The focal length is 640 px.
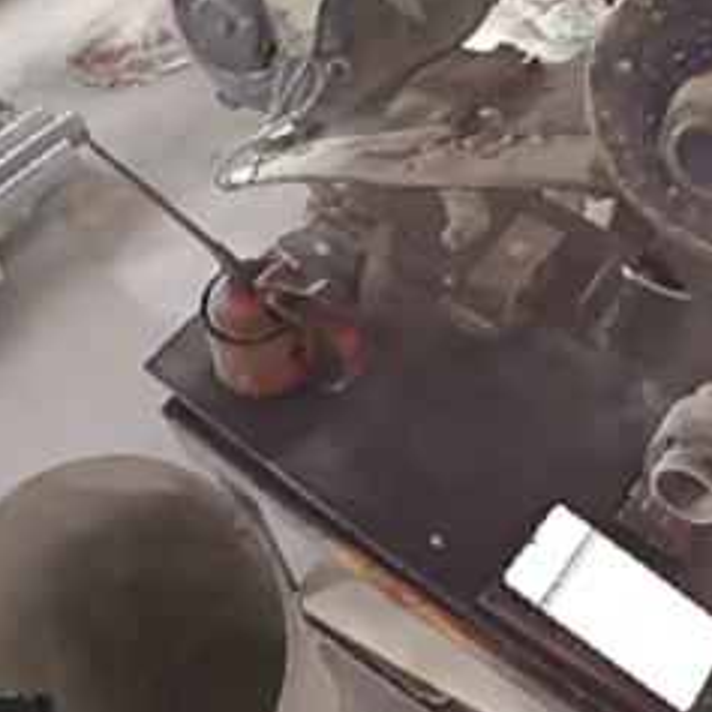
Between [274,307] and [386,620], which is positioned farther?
[386,620]

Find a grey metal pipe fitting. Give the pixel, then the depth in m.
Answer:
(686, 428), 0.330 m

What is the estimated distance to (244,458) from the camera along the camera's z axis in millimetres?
495

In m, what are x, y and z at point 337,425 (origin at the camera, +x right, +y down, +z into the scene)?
(-0.013, 0.050, 0.461)

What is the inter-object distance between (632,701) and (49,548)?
1.142ft

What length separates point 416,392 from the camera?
47.4cm

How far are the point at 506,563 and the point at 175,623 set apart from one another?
212 millimetres

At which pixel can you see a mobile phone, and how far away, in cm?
[605, 623], 36.0 cm

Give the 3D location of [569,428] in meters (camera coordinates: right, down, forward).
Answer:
(0.158, 0.051, 0.453)

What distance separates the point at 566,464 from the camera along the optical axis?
0.437 metres

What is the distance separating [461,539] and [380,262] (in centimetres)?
20.7

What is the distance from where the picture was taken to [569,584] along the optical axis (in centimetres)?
37.7

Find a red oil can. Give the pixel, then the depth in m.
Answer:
(271, 304), 0.404 m

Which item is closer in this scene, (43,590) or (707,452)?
(43,590)

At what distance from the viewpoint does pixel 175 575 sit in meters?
0.259

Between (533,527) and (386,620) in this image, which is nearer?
(533,527)

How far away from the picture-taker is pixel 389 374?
0.484 m

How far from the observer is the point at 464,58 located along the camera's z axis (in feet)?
1.403

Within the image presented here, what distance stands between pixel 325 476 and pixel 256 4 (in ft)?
1.018

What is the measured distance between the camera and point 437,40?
1.297ft
